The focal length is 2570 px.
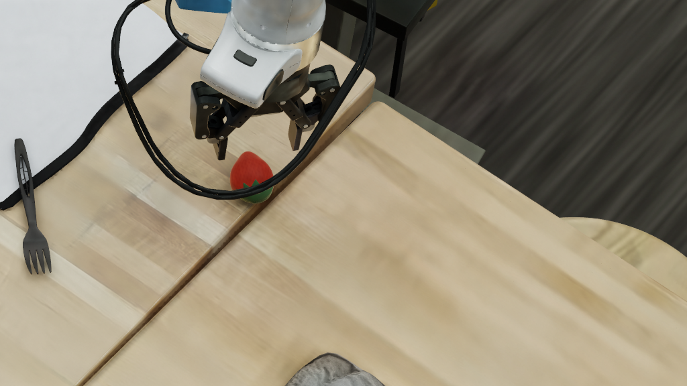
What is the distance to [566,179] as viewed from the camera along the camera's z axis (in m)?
3.94

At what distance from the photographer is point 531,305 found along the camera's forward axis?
253.8cm

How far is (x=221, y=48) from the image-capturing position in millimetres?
2340

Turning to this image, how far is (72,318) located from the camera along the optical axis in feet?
8.08

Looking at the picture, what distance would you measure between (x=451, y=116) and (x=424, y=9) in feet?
3.31

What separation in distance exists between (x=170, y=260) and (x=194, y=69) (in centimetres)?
24.6

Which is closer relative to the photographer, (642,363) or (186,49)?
(642,363)

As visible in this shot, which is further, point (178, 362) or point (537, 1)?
point (537, 1)

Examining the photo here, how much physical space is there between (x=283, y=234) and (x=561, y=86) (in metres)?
1.57

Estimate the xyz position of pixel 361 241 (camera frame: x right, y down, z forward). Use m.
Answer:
(0.018, 0.048, 2.561)

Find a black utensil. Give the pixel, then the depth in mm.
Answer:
[35, 244], 2508 mm

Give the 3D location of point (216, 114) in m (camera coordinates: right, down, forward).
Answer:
(-0.123, -0.076, 2.485)

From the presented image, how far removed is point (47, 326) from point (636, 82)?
5.969 feet

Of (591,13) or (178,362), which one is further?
(591,13)

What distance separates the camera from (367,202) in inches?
102.01

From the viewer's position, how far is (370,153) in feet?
8.63

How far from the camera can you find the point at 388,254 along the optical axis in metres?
2.56

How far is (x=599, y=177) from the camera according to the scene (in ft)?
12.97
